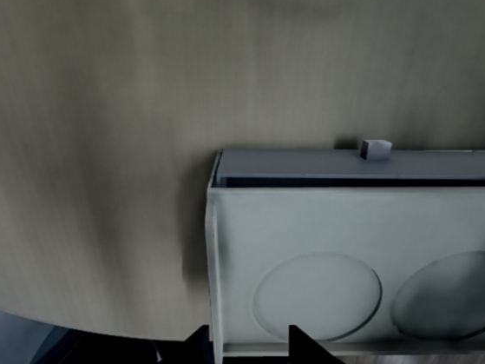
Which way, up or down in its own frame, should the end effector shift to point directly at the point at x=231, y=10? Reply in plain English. Move up.
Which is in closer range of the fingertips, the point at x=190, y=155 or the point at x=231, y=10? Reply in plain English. The point at x=190, y=155 sits closer.
